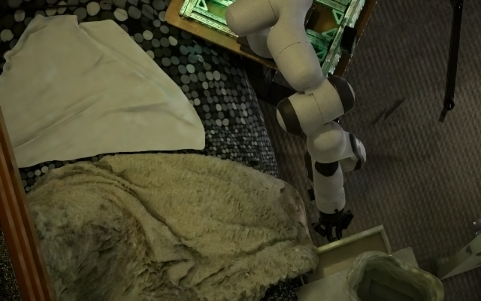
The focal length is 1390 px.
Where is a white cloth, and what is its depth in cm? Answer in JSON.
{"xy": [58, 100], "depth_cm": 425.5}
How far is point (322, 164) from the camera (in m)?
4.047
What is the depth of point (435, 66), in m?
5.000
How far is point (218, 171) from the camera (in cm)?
422.0
